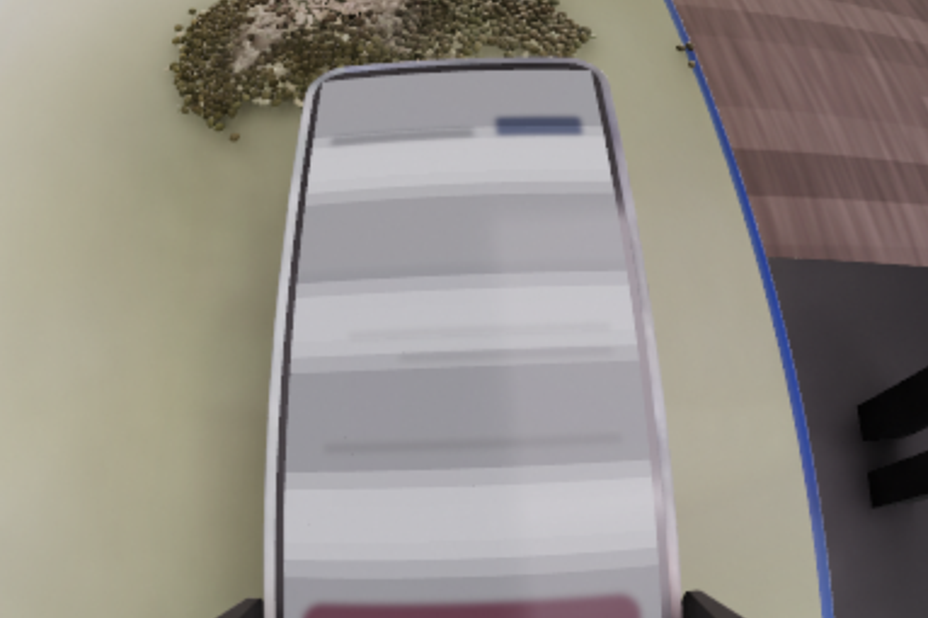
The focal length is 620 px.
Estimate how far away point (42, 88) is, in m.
0.258
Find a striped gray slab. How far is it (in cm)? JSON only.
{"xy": [427, 289], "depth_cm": 12.1}
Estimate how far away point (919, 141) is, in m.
1.230
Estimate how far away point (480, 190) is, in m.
0.128
